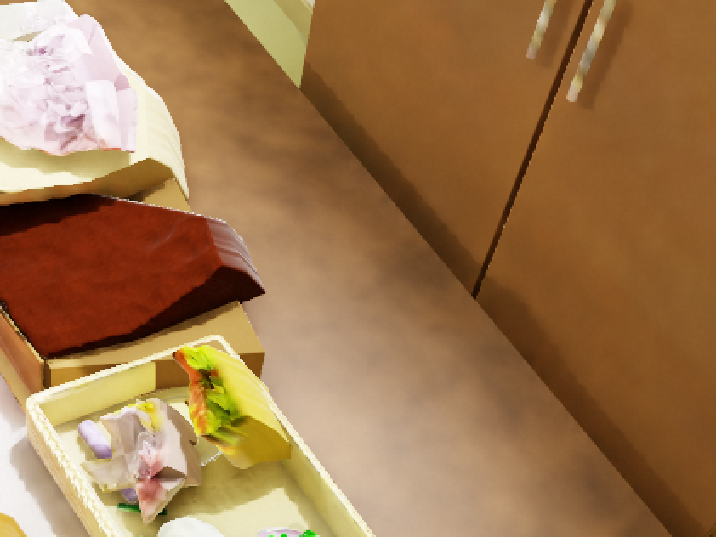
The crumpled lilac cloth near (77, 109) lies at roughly 1.26 m from the camera.
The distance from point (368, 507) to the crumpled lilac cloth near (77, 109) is 0.54 m.
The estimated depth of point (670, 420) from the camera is 1.32 m.
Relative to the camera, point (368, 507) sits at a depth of 1.21 m.
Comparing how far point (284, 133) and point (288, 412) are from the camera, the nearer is point (288, 412).
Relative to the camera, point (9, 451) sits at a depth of 1.19 m.
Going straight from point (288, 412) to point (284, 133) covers 0.48 m.
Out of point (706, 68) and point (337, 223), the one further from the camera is point (337, 223).
